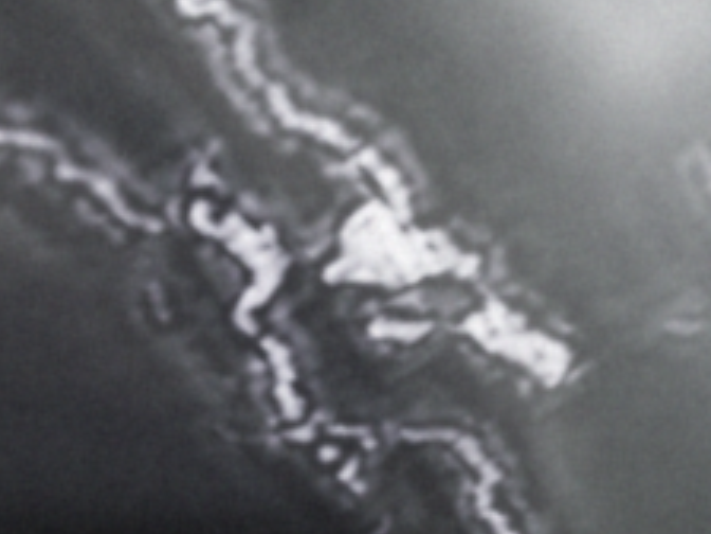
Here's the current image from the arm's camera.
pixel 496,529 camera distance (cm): 22.5
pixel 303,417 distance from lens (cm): 21.5
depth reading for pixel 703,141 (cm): 20.2
